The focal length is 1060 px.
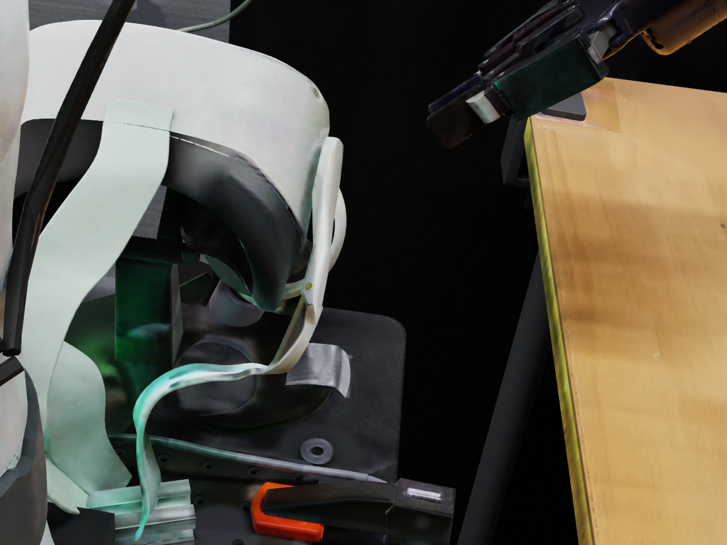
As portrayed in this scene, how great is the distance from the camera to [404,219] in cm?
115.3

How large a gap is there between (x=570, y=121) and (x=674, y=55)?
171mm

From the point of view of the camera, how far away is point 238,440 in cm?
62.6

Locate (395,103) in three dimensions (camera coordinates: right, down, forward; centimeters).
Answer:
(3.2, -16.9, 106.3)

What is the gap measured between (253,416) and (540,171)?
360 mm

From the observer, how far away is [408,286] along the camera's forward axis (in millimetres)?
1211

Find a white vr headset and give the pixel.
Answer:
(248,125)

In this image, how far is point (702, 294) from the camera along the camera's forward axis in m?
0.77

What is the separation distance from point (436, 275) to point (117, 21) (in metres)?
0.87

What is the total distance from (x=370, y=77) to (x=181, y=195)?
0.50 m

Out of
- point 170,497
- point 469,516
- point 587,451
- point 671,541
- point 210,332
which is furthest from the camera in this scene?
point 469,516

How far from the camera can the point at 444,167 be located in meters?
1.11

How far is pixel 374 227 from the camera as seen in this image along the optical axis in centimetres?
115.9

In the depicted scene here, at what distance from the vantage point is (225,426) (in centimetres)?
62.5

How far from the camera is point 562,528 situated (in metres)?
1.49

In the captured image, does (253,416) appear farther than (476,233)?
No

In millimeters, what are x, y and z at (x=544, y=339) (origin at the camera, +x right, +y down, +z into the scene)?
(192, 71, 1122)

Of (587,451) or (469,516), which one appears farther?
(469,516)

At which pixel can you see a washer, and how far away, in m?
[328,450], 0.623 m
